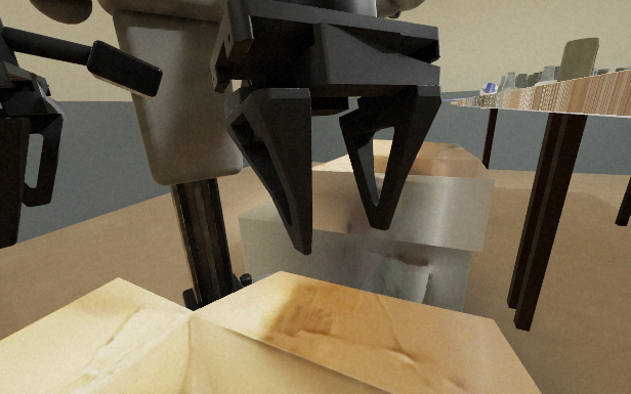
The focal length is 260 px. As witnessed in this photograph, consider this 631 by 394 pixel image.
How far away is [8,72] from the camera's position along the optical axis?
0.478 ft

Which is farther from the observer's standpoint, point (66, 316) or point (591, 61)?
point (66, 316)

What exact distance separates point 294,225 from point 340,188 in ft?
2.512

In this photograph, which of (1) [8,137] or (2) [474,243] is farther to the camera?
(2) [474,243]

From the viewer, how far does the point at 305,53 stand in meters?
0.101

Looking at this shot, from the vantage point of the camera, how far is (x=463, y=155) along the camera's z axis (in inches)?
39.01

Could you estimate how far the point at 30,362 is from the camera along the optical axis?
291mm

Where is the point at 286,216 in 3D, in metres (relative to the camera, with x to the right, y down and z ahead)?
(-0.015, 0.010, 0.136)

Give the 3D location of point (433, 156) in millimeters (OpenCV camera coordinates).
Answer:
(464, -160, 1024)

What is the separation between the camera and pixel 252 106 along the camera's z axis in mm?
95

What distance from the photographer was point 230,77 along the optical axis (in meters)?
0.142

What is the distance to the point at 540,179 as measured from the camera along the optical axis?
2.821 feet

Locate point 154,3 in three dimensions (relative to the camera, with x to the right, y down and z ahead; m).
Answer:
(-0.242, -0.291, 0.400)

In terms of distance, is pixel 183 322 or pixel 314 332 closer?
pixel 314 332

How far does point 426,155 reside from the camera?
1.040m

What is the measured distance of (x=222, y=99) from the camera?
50.1 centimetres

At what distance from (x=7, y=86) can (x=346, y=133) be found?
189mm

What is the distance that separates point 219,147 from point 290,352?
384 mm

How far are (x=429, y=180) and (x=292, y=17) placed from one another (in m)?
0.758

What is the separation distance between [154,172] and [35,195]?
10.09 inches

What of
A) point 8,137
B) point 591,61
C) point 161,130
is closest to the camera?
point 8,137

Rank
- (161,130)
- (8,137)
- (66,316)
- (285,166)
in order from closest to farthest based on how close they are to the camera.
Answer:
(285,166) → (8,137) → (66,316) → (161,130)

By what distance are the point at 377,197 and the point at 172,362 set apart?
0.360 metres
